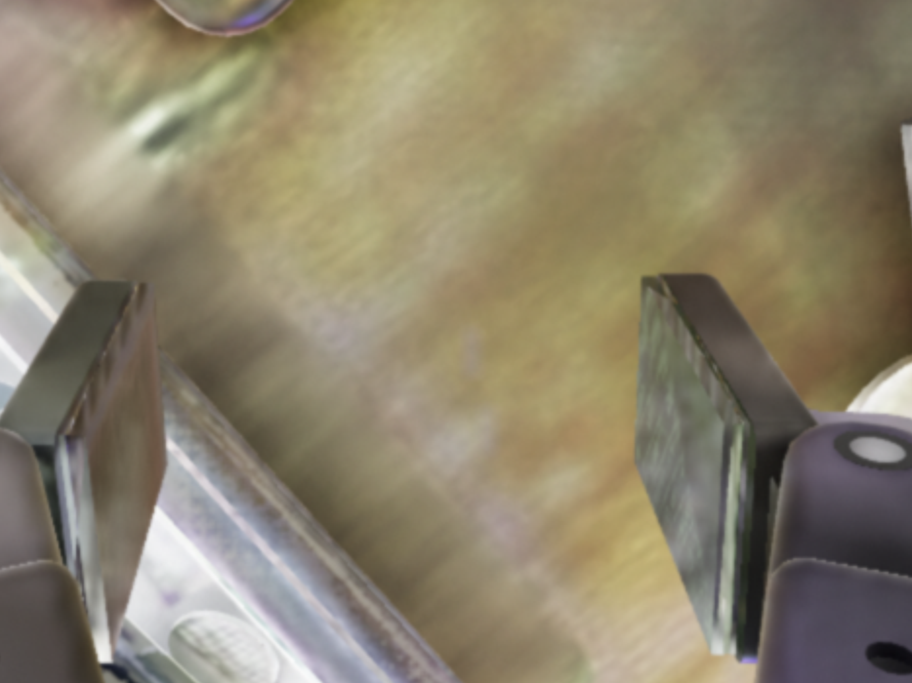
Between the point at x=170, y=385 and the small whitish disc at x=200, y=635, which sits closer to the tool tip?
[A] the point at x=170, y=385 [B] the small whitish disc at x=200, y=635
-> A
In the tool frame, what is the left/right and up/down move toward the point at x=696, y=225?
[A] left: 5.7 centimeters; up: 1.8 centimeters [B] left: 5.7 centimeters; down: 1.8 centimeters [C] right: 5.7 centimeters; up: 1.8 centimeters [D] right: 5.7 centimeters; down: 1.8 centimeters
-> D
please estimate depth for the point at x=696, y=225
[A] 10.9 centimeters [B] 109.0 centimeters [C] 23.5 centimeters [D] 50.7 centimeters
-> C
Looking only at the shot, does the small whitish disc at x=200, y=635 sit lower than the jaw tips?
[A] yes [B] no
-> A
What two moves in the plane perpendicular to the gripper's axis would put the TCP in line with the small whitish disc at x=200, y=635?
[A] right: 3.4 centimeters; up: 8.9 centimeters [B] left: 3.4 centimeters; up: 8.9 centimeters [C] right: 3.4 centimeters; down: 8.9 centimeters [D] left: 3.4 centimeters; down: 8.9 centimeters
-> D
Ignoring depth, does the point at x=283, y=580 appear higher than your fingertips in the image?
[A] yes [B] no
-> B
